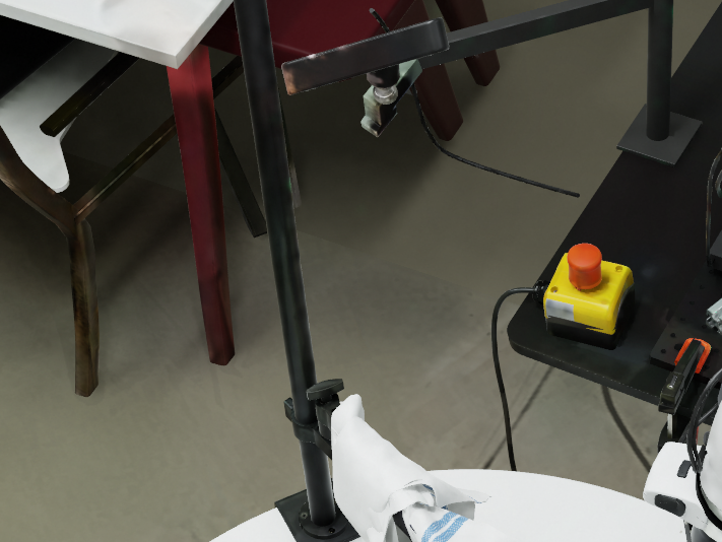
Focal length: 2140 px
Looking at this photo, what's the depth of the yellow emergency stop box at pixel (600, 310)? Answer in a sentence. The scene depth at the yellow emergency stop box at pixel (600, 310) is 7.5 feet.
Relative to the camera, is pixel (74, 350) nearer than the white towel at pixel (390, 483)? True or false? False
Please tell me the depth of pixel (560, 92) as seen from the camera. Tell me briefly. The scene depth at pixel (560, 92) is 12.4 feet.
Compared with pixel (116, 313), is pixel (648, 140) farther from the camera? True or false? False
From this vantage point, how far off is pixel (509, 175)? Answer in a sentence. Seen from the camera, pixel (509, 175) lies at a depth of 8.3 feet.
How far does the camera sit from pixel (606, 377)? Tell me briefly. Measured from the camera, pixel (606, 377) is 7.6 feet away.
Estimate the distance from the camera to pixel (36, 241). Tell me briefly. Looking through the camera, pixel (36, 241) is about 11.9 feet away.
